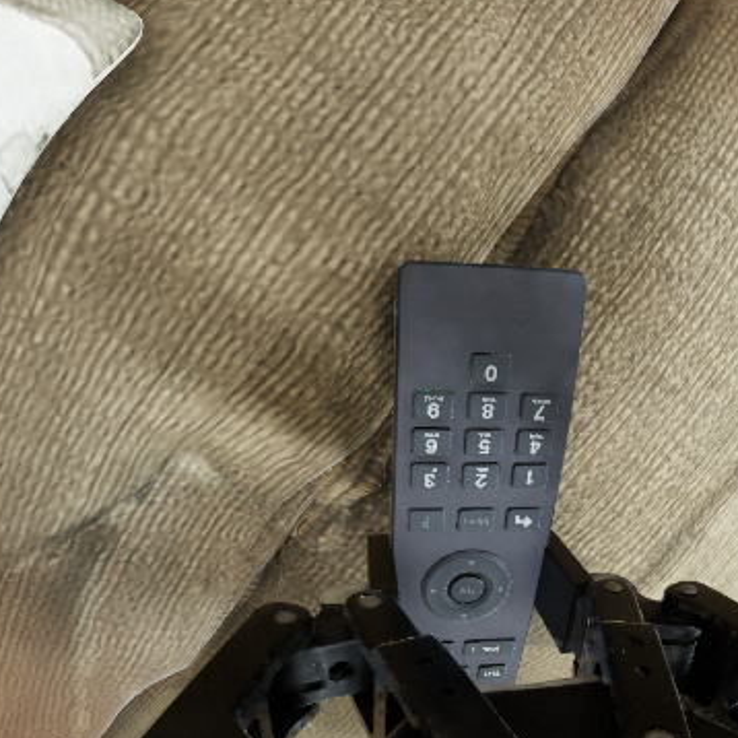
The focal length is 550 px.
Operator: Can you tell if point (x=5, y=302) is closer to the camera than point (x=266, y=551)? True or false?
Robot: True.
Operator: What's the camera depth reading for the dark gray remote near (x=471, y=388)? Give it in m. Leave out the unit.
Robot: 0.131
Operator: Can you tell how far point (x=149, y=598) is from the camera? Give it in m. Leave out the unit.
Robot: 0.159
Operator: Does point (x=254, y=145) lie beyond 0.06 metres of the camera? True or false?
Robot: True.
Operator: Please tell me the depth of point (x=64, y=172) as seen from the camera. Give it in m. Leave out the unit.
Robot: 0.119
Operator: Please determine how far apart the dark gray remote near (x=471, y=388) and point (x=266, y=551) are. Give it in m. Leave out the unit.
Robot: 0.102
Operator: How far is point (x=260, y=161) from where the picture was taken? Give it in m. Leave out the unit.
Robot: 0.131
